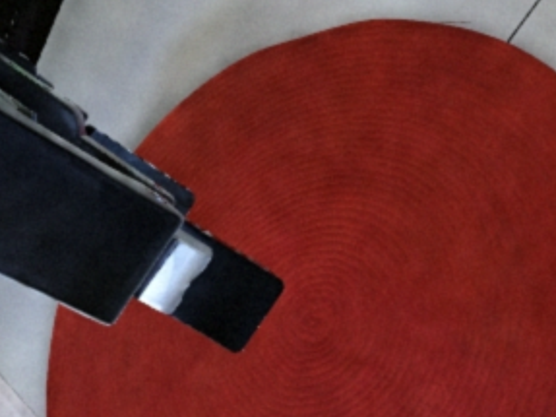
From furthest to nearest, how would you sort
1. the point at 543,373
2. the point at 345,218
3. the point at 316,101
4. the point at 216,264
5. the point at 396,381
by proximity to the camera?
the point at 316,101 > the point at 345,218 > the point at 396,381 > the point at 543,373 > the point at 216,264

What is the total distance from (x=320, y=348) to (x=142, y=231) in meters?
0.386

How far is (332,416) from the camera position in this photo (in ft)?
1.875

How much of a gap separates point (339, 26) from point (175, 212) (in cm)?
46.5

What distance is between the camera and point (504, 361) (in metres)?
0.534

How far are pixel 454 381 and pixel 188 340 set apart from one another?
0.553 feet

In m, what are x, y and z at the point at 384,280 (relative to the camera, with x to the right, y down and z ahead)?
(0.057, 0.038, 0.586)

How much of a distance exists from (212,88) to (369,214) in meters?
0.154

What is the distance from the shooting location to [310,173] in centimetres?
63.7

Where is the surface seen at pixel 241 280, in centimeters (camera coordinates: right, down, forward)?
(-0.9, 1.7, 25.9)

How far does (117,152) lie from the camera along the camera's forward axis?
307 mm

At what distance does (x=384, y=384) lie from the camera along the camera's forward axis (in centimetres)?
56.3

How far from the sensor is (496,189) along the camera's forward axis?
57.2 centimetres

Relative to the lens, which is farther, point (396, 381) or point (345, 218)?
point (345, 218)

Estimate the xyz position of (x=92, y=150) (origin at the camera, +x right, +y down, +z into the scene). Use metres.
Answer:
(-0.039, -0.012, 0.234)

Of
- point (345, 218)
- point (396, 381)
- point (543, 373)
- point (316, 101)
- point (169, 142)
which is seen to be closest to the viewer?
point (543, 373)

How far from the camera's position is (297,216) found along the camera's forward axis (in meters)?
0.631

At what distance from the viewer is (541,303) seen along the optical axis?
0.535m

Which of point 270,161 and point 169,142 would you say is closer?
point 270,161

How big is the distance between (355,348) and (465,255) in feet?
0.249

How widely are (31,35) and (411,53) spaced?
0.273m

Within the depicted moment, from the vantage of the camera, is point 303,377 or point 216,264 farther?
point 303,377

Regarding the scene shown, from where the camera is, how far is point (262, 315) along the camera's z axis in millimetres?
264
